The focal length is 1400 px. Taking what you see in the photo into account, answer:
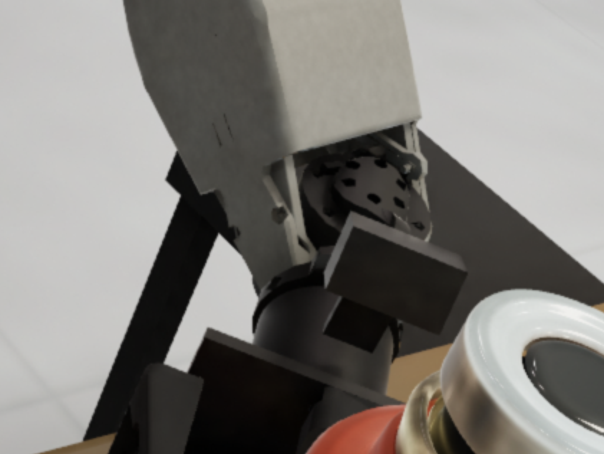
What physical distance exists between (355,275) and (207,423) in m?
0.101

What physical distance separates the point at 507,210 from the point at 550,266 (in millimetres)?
70

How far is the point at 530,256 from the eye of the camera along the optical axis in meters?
1.047

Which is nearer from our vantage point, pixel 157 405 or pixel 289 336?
pixel 157 405

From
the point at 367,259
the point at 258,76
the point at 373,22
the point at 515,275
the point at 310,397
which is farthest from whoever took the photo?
the point at 515,275

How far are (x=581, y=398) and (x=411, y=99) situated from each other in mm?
389

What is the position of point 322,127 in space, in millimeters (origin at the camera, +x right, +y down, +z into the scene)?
(8, -42, 589)

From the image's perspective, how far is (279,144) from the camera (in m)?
0.580

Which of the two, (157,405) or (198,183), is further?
(198,183)

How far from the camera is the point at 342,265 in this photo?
469 mm

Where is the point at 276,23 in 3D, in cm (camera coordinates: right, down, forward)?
(-1.1, -8.3, 57.6)

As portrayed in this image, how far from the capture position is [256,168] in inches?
23.30

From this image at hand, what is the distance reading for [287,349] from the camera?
0.534 metres

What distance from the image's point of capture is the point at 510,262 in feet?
3.371

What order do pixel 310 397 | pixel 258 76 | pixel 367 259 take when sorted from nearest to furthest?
pixel 367 259 < pixel 310 397 < pixel 258 76

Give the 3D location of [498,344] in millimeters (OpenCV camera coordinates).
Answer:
(35, 21, 252)

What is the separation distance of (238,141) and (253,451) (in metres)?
0.135

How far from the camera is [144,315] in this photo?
1040 mm

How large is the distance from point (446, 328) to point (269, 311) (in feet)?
1.219

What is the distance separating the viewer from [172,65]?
24.18 inches

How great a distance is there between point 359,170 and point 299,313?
8.8 cm

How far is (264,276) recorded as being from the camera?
604 millimetres

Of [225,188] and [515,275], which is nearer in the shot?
[225,188]
